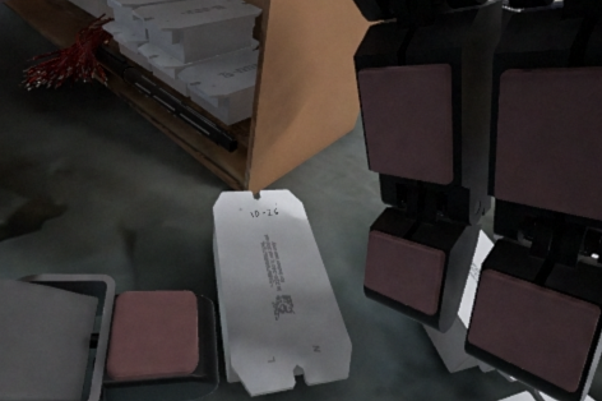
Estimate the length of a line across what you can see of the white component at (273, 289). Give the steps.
True span ≈ 4.1 cm
Opposite edges: (218, 296), (330, 283)
Span in pixels = √((330 − 218)² + (296 − 283)²) = 113 px
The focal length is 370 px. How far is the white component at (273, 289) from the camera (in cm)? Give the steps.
Distance = focal length × true span / span in pixels = 370 × 4.1 / 113 = 13.4 cm
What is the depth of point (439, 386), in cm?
13.9
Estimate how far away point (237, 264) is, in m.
0.136
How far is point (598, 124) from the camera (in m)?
0.066
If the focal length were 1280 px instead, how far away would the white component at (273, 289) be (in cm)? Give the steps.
Distance = focal length × true span / span in pixels = 1280 × 4.1 / 113 = 46.4 cm
